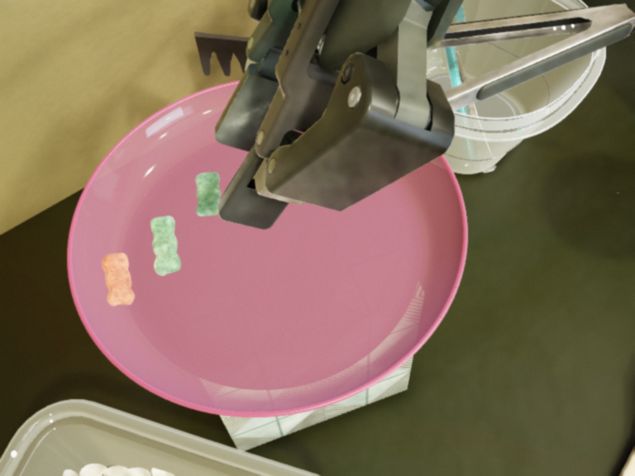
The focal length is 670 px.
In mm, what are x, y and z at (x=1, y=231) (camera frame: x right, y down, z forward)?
(-234, -5, 499)

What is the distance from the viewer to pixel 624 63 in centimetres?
56.4

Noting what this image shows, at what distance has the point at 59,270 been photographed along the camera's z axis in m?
0.48

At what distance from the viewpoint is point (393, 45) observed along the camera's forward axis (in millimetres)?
173

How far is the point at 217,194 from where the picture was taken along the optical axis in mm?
341

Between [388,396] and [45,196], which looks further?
[45,196]

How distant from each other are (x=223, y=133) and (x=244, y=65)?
0.616 feet

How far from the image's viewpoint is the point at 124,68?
466 mm

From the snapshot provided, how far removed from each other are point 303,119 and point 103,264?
152 millimetres

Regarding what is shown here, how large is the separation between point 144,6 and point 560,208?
1.058 ft

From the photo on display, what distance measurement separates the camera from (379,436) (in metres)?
0.41

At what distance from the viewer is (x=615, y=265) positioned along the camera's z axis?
1.517 ft

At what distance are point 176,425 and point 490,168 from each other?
29.0 centimetres

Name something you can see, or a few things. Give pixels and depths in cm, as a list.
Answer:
- orange sweet [120, 263]: 31.9 cm
- pale green sweet [166, 251]: 32.3 cm

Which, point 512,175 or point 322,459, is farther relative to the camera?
point 512,175

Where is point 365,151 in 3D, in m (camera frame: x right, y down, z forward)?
(0.012, -0.022, 0.173)

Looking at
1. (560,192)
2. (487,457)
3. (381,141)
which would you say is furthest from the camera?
(560,192)

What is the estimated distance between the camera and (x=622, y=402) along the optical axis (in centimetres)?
41.2
